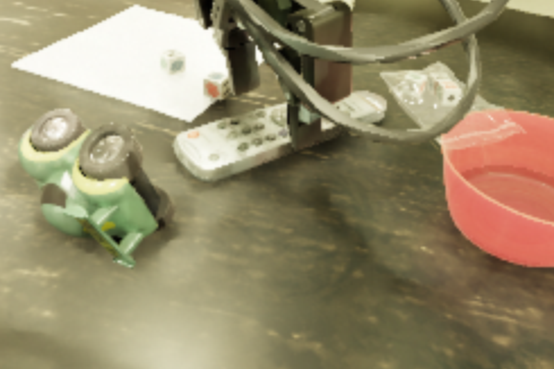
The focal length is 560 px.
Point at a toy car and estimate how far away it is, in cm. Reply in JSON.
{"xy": [68, 168], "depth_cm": 27.9}
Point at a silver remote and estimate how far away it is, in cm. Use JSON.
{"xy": [256, 143], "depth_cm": 36.7}
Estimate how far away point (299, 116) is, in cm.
33.7
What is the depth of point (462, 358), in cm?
26.6
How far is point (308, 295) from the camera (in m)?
0.288
